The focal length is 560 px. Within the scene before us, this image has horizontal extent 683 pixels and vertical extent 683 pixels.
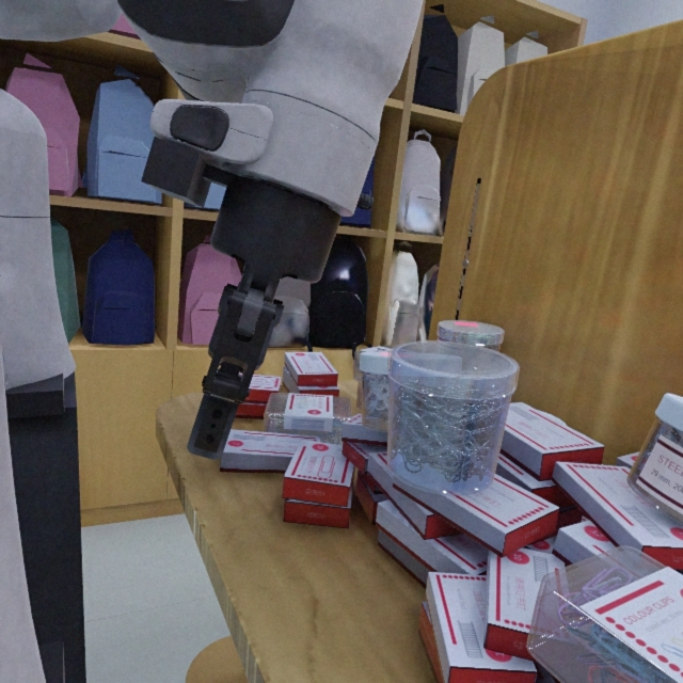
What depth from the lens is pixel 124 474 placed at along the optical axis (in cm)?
187.6

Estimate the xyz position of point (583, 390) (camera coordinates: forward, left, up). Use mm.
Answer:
(445, -194, -39)

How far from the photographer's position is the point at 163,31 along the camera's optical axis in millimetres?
309

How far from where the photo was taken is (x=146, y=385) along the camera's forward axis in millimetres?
1835

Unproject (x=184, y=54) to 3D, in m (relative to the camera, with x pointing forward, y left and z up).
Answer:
(0.323, 0.092, 0.167)

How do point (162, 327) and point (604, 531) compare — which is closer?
point (604, 531)

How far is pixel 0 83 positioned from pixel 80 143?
27.7cm

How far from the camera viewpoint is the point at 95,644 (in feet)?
4.61

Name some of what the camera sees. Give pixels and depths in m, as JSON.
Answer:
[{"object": "staple carton", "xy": [509, 515], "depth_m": 0.238}]

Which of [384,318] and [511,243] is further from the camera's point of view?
[384,318]

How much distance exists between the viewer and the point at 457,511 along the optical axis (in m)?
0.24

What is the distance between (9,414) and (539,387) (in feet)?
1.44

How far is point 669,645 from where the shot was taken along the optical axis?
15.1 cm

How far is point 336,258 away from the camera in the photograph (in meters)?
2.09

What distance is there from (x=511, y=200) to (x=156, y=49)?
0.33 m

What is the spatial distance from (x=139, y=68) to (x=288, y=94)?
183.4 centimetres

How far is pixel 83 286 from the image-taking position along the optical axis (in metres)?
2.04

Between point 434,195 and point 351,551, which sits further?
point 434,195
